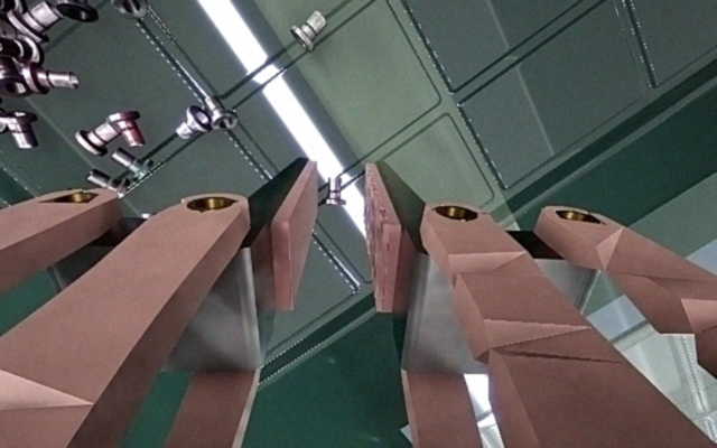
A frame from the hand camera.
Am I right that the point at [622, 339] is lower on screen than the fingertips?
Yes.
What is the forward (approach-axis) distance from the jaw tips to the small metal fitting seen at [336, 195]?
The small metal fitting seen at [336, 195]: 0.5 cm.
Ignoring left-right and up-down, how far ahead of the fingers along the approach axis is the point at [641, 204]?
About 2.4 cm, forward only.
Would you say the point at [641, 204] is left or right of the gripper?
Confirmed: right.
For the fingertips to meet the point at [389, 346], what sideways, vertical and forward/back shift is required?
Should be 2.1 cm right, 8.2 cm down and 0.8 cm forward.
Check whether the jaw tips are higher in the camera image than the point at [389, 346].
Yes.
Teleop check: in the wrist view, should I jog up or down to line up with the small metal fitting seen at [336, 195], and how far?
0.4 cm down relative to the gripper axis.
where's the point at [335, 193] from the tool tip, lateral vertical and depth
0.2 cm left, 0.3 cm down and 0.6 cm forward.
